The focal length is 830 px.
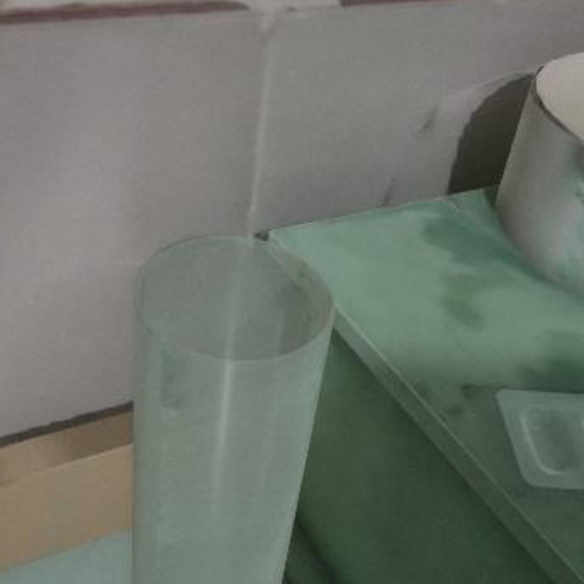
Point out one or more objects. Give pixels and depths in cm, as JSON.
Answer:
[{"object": "translucent cylinder", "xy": [223, 353], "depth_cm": 26.6}]

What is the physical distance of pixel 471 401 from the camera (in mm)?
209

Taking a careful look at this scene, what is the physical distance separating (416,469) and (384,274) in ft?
0.183

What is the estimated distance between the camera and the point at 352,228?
265mm

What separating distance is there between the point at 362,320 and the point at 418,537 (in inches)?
2.57

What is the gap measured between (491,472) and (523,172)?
4.18 inches

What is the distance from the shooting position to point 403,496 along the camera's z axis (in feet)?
0.804

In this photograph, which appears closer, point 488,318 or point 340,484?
point 488,318

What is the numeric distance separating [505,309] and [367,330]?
4.3 cm

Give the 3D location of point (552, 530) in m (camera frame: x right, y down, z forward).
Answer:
(0.055, 0.050, 0.182)

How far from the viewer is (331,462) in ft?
0.925

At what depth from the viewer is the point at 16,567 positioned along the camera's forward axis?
0.294m

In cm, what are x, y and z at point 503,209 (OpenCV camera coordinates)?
(6.9, -2.7, 27.4)

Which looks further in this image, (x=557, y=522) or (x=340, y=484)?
(x=340, y=484)

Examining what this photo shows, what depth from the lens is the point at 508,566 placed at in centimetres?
20.8

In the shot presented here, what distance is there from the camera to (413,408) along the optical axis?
210 mm

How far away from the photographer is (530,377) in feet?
0.718
